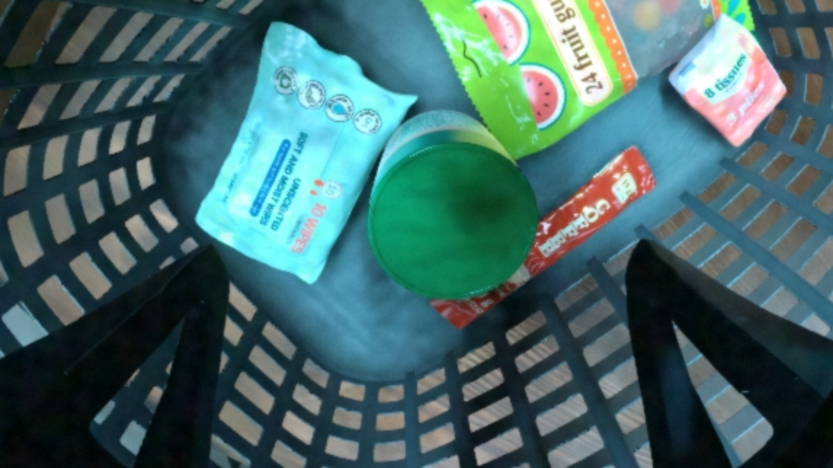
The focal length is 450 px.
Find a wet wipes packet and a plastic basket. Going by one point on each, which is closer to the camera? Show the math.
Wet wipes packet: pixel (288, 160), depth ≈ 21.7 cm
Plastic basket: pixel (403, 349), depth ≈ 28.6 cm
Comparison: 21.7 < 28.6
Closer: wet wipes packet
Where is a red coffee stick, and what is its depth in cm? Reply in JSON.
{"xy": [624, 172], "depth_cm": 24.2}
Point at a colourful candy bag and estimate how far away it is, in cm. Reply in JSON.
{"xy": [570, 37], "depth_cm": 20.2}
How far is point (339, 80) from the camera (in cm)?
20.7
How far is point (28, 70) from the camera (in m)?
0.094
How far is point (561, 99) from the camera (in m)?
0.216
